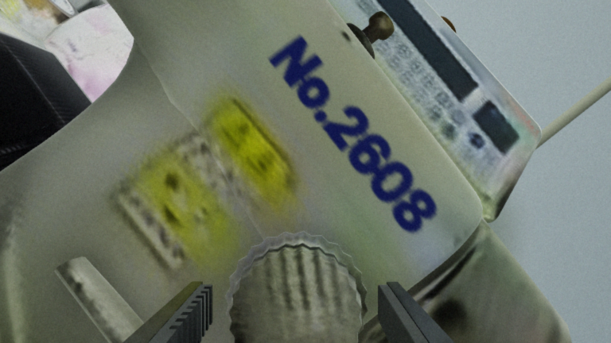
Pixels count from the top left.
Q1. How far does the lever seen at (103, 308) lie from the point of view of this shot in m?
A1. About 0.117 metres.

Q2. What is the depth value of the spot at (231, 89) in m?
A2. Estimated at 0.142 metres.

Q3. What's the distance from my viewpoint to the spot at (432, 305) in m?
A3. It's about 0.130 metres away.

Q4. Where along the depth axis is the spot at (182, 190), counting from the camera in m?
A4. Somewhere near 0.140 metres.

